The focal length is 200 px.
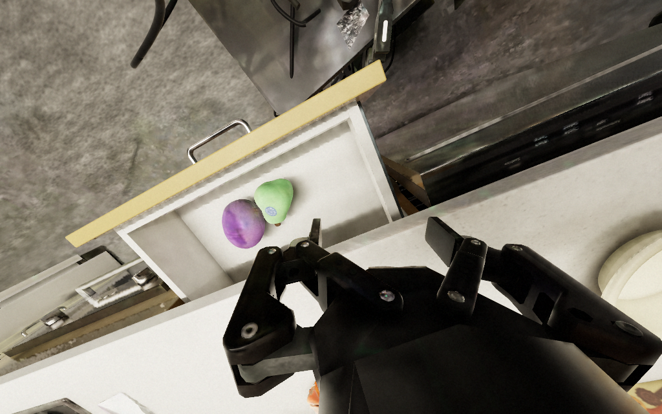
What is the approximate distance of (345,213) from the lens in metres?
0.374

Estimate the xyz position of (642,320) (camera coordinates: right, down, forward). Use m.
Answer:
(0.334, 0.122, 0.211)

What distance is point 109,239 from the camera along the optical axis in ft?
4.247

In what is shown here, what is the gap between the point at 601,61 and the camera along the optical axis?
0.339 m

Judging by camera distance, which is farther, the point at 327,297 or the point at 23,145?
the point at 23,145

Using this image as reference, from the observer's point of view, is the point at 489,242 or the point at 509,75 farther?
the point at 509,75

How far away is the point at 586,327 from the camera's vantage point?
0.066 m

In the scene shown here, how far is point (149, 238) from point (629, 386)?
474mm

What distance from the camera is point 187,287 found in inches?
13.68

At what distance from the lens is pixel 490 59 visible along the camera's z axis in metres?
0.855

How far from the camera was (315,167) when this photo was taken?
0.344 meters

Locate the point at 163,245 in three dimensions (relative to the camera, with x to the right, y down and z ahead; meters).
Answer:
(-0.288, 0.066, 0.339)

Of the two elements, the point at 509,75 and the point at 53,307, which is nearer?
the point at 509,75

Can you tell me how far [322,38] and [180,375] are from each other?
540 mm

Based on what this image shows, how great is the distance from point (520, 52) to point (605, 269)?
109.9 cm

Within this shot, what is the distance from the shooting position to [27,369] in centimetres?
34.9

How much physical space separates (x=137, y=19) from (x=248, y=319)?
1.412 m
